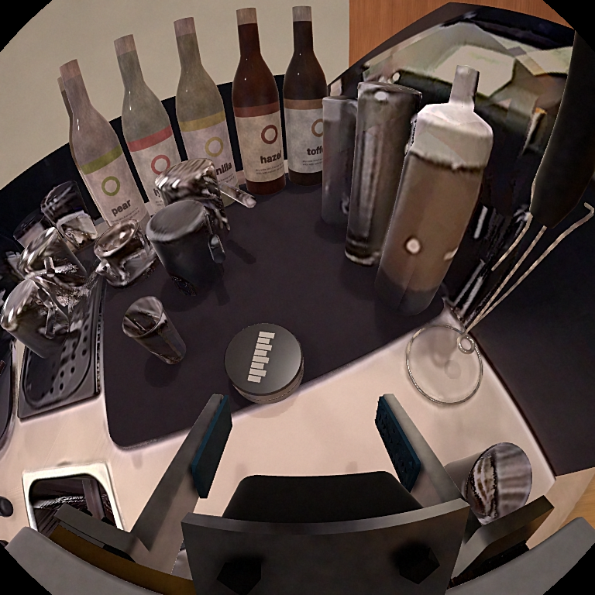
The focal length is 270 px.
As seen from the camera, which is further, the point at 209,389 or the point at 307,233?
the point at 307,233

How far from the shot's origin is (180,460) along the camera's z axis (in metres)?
0.076

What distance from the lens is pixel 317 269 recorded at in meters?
0.309

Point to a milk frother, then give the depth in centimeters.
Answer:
[556,176], 7.2 centimeters

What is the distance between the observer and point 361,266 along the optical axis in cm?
30.8

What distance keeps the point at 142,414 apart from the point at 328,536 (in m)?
0.263

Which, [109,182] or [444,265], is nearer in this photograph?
[444,265]

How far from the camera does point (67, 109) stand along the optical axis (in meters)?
0.217

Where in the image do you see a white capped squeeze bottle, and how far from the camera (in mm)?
(428, 211), 166 mm

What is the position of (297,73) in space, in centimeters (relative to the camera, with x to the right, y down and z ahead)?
(0.1, -30.7, 27.5)

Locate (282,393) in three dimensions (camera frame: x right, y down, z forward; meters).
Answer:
(-0.012, 0.076, 0.200)

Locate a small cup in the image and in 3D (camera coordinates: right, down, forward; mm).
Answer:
(136, 324), at (-147, 24, 211)

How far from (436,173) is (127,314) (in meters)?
0.265

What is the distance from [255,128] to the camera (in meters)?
0.316

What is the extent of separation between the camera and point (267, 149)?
1.139ft

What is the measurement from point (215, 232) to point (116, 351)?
0.193 meters

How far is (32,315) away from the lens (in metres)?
0.203

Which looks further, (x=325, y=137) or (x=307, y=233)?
(x=307, y=233)

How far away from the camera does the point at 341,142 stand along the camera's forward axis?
256 mm

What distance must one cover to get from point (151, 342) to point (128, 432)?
101mm
